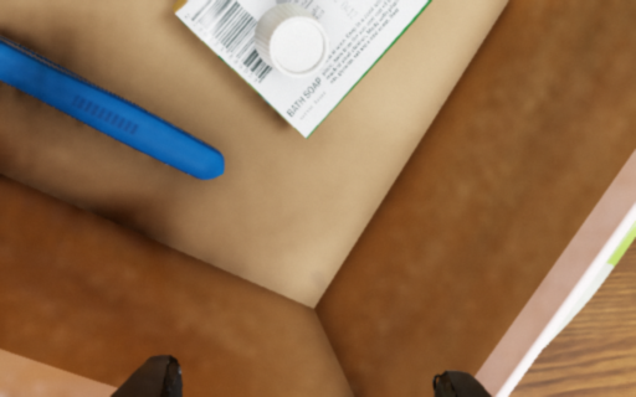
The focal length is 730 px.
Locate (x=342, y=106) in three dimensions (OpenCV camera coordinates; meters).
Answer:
(0.008, -0.031, 0.242)

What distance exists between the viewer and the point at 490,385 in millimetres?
174

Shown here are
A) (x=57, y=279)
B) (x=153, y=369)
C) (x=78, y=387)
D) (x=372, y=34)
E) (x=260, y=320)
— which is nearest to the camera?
(x=153, y=369)

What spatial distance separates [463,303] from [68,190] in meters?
0.126

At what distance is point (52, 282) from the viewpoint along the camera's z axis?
0.608 ft

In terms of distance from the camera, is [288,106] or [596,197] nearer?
[596,197]

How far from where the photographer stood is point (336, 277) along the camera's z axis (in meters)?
0.264

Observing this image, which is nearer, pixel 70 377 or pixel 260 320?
pixel 70 377

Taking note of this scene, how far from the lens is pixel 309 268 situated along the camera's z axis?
0.858ft

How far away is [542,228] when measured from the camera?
18.2cm

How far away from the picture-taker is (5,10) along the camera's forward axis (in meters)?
0.208

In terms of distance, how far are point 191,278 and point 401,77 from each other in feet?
0.312

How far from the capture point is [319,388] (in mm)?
213

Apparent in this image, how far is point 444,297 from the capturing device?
204 millimetres

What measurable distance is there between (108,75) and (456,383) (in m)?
0.166

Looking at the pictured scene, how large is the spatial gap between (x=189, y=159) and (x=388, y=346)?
0.083 m

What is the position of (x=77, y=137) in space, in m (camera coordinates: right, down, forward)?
(-0.074, -0.019, 0.225)
